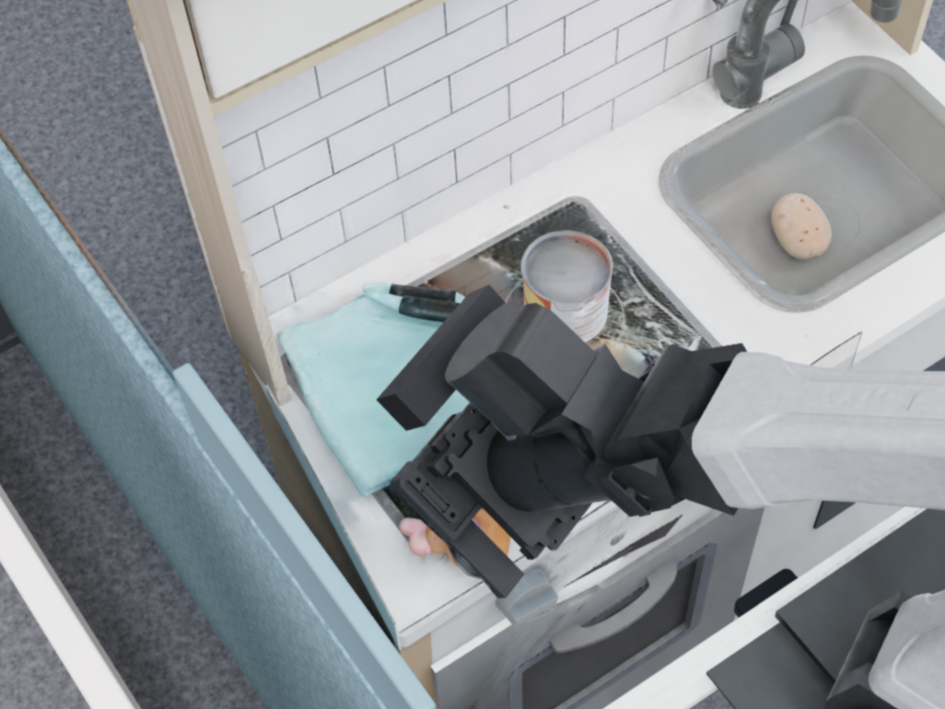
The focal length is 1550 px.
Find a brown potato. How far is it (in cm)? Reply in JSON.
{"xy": [799, 212], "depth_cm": 124.3}
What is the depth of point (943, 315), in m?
1.236
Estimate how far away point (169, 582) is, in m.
1.767
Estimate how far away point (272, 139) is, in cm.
101.9
